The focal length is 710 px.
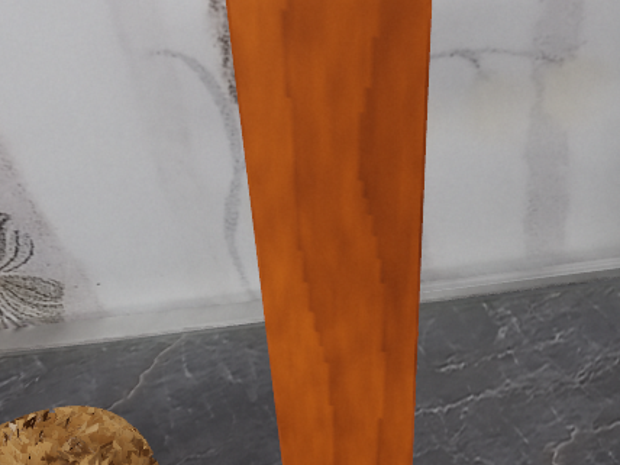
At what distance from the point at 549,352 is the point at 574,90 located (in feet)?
0.505

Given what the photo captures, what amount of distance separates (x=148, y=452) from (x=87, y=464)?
0.021 m

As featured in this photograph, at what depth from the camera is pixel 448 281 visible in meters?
0.475

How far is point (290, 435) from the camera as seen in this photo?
0.236 feet

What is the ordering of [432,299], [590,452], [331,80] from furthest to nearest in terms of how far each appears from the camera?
[432,299], [590,452], [331,80]

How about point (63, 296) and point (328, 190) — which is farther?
point (63, 296)

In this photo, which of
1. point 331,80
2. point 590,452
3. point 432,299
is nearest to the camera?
point 331,80

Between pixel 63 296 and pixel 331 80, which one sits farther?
pixel 63 296

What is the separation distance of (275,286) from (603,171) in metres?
0.430

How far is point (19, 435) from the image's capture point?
204 millimetres

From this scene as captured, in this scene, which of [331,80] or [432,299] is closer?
[331,80]

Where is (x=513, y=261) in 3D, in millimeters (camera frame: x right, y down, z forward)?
(141, 20, 482)

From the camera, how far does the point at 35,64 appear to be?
0.397 meters

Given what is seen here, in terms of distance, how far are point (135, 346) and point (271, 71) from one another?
0.419 m

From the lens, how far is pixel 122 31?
0.387m

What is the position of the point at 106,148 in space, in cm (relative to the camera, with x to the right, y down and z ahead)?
(-12.0, -4.9, 42.9)

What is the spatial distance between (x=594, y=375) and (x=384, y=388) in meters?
0.352

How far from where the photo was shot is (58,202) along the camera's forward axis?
45.0 cm

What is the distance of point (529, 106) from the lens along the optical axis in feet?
1.372

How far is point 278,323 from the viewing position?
64 millimetres

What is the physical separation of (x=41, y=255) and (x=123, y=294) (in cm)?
5.9

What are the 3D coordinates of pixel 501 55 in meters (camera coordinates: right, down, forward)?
(0.108, -0.099, 0.399)

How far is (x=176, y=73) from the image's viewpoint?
0.402 metres
